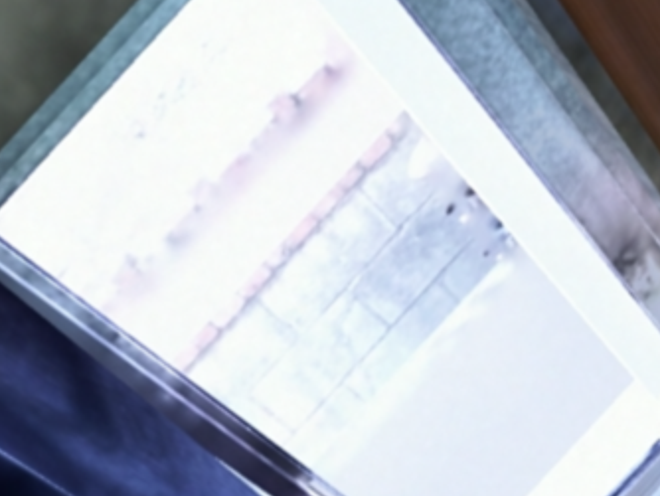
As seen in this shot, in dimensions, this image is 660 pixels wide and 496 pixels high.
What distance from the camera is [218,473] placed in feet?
3.081

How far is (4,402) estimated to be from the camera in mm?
831

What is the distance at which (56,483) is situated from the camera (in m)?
0.846

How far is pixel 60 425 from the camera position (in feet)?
2.770

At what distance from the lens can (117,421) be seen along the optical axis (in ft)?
2.833

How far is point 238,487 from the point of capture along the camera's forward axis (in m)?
0.954

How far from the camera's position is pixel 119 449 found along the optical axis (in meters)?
0.862
